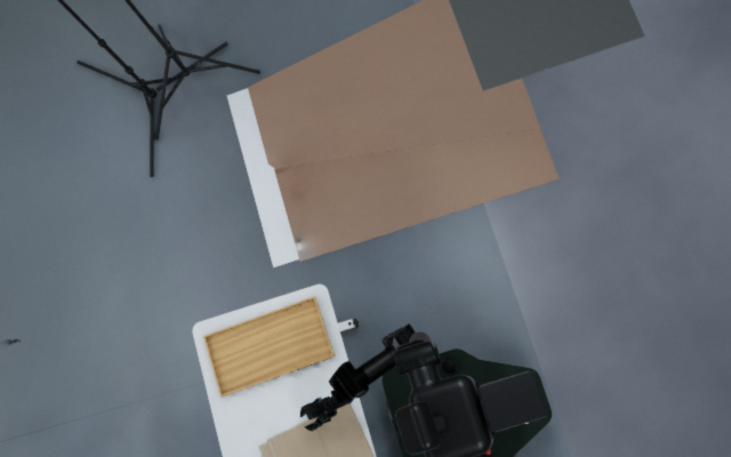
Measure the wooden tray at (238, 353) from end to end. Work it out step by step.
Actual size ≈ 47.2 cm
Edges: (214, 365), (322, 327)
Apparent size = √((322 - 214)² + (365 - 327)²) = 114 px
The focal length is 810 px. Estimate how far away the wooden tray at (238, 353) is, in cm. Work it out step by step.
Depth = focal length × actual size / apparent size = 810 × 47.2 / 114 = 335.4 cm
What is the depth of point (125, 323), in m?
4.230
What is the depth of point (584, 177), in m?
4.098
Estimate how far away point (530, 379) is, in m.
2.488
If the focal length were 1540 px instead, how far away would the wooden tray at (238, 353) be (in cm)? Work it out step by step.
Depth = focal length × actual size / apparent size = 1540 × 47.2 / 114 = 637.6 cm
